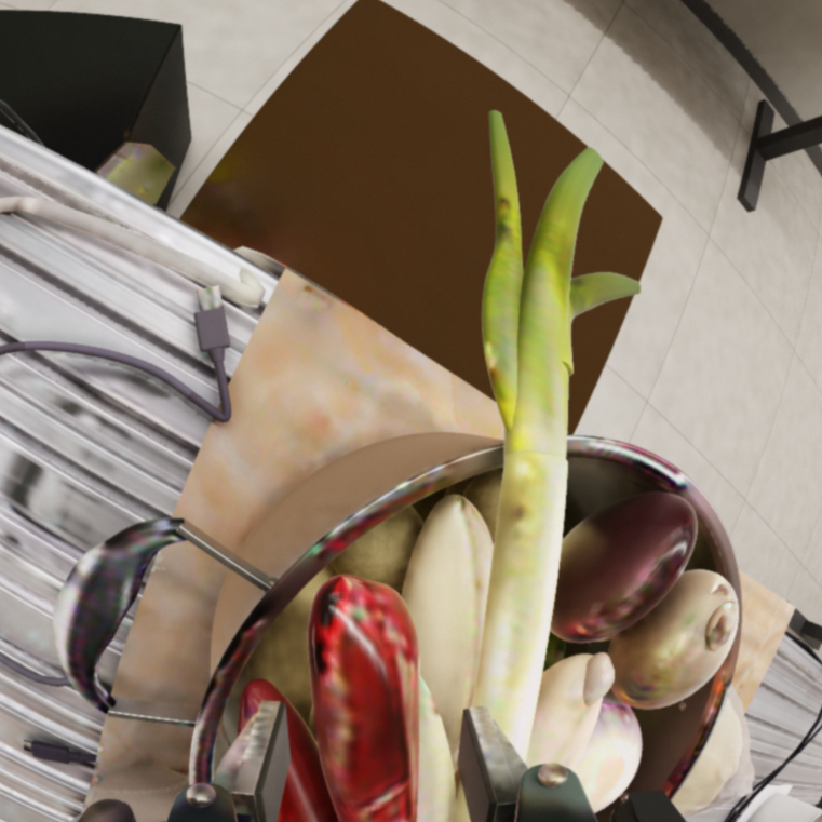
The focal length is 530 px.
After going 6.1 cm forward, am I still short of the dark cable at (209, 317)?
yep
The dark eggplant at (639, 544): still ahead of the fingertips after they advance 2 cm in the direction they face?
yep
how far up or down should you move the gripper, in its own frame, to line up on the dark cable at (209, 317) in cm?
up: 12.5
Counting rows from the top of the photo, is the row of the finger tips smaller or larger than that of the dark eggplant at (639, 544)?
larger
